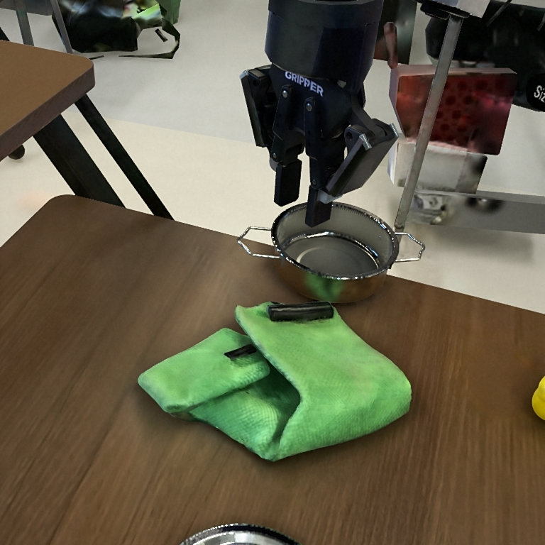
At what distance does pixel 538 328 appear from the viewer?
19.51 inches

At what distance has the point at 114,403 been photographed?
406 millimetres

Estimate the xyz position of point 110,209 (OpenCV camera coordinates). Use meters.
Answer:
(-0.138, -0.053, 0.561)

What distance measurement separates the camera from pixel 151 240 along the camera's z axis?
21.03 inches

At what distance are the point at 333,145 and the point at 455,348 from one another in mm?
171

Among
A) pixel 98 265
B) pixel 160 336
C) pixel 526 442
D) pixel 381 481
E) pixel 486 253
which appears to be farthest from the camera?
pixel 486 253

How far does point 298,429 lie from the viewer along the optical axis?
1.202 feet

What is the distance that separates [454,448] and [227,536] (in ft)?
0.50

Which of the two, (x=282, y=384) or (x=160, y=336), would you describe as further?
(x=160, y=336)

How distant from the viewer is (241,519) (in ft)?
1.16

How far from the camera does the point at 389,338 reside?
0.47 m

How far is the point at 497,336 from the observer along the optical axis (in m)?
0.48

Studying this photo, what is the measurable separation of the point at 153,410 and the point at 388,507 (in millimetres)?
150

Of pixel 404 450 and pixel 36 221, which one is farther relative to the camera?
pixel 36 221

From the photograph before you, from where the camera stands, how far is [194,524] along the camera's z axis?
0.35 meters

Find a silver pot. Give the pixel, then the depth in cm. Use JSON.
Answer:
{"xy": [326, 251], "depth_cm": 54.2}

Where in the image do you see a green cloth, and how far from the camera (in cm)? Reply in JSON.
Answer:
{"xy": [340, 395], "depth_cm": 37.3}

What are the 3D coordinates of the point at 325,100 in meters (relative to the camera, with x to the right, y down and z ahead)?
(0.036, -0.118, 0.450)

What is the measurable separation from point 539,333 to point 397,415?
0.501 feet
